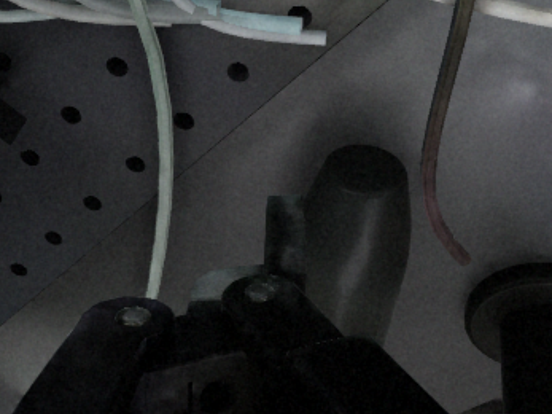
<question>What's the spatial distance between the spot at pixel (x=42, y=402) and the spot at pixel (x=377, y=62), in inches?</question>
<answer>6.7 in.</answer>
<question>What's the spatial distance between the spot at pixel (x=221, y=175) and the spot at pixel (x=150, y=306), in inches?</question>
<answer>6.5 in.</answer>
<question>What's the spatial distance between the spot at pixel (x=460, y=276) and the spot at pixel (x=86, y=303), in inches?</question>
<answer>5.9 in.</answer>
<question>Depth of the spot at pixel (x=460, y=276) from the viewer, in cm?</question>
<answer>29.7 cm.</answer>
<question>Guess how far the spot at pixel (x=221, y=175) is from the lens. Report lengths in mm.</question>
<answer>282 mm.</answer>
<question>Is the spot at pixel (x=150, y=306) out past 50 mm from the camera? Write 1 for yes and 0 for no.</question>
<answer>1</answer>
